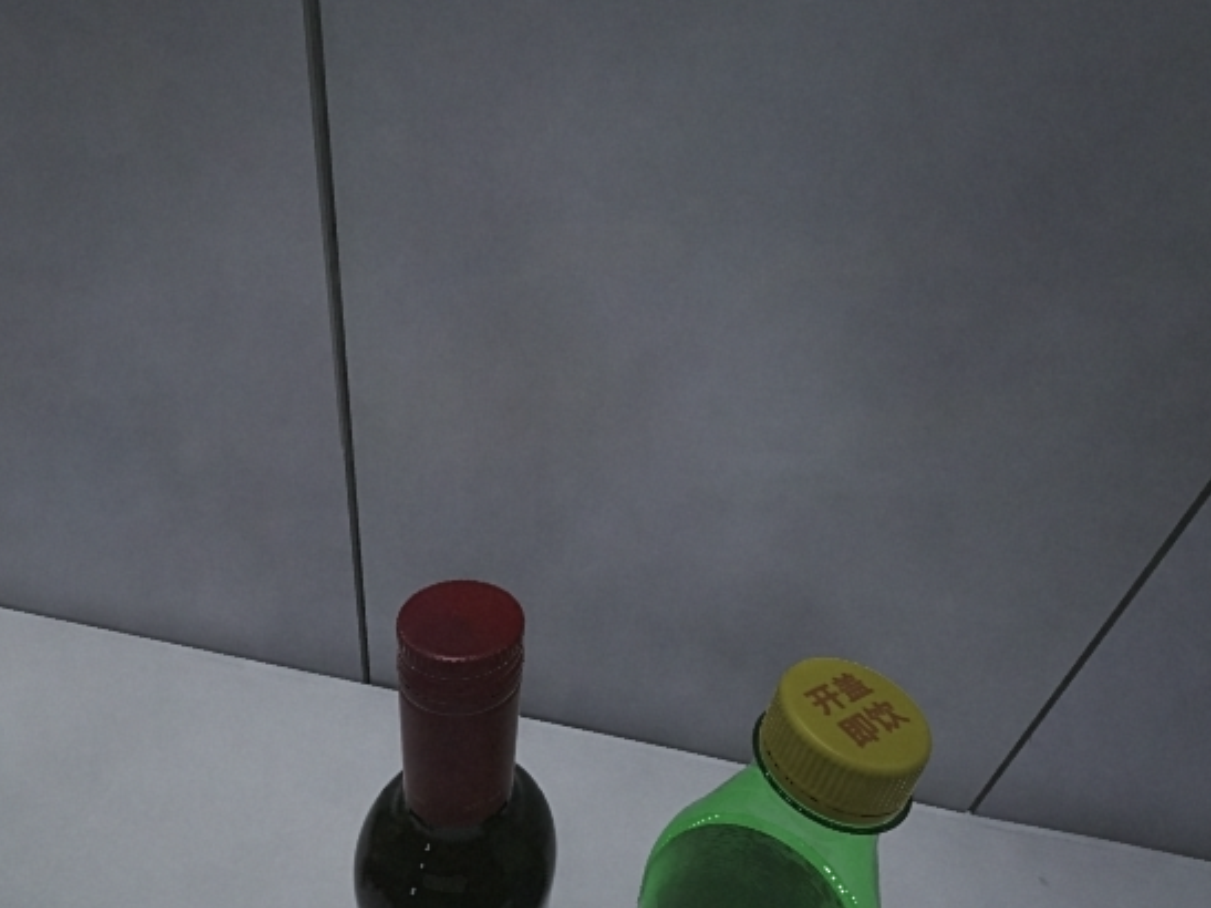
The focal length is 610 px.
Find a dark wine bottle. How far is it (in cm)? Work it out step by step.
Location: (477, 886)
Endpoints: (354, 855), (557, 855)
Size in the image = 557 - 354 = 203 px
True size: about 5.8 cm
Distance from the camera = focal length * true size / size in the image = 610 * 5.8 / 203 = 17.4 cm
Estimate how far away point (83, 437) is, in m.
0.358
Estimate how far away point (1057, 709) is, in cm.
33.9
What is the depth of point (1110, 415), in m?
0.261
